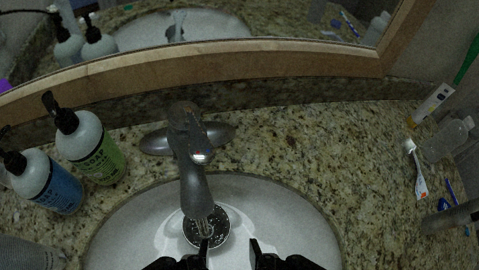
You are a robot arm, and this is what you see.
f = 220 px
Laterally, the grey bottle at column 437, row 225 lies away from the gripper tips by 16.1 in to the right.
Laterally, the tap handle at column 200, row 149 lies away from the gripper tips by 1.1 in to the left.
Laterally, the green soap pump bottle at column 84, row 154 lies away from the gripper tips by 6.6 in to the left.
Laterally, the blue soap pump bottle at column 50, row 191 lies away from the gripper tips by 8.8 in to the left.
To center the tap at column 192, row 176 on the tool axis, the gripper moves 1.5 in to the left and 2.3 in up.
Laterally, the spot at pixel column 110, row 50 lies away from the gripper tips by 5.9 in to the left.
